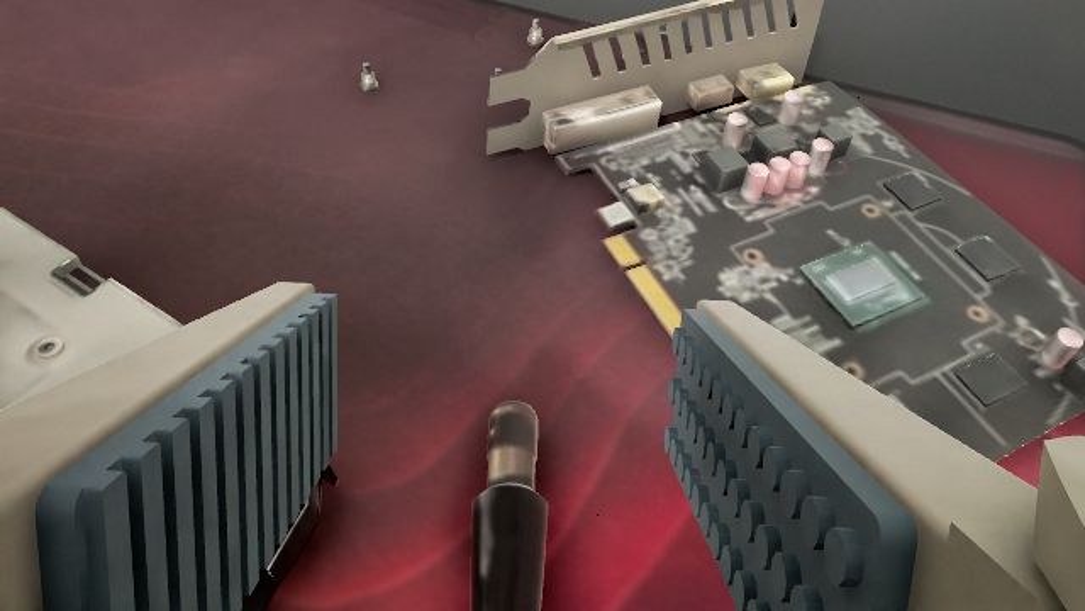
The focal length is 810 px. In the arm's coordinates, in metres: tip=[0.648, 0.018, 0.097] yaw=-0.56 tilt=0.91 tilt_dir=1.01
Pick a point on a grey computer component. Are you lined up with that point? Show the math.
Grey computer component: pixel (951, 323)
Going straight down, the gripper lands at: (499, 599)
Error right in the image ≈ 0.117 m
Error up in the image ≈ 0.081 m
Image right, in the arm's axes = (cos(yaw), sin(yaw)) = (cos(-0.56), sin(-0.56)) = (0.847, -0.531)
Image up, in the arm's axes = (-sin(yaw), cos(yaw)) = (0.531, 0.847)
Move = error right × image right + error up × image up = 0.117 × (0.847, -0.531) + 0.081 × (0.531, 0.847) = (0.142, 0.006) m
Target = tip + move = (0.648, 0.018) + (0.142, 0.006) = (0.790, 0.024) m
Distance to move = √(0.142² + 0.006²) = 0.142 m
Lined up (within 0.02 m)? 0.142 ≥ 0.02, so no
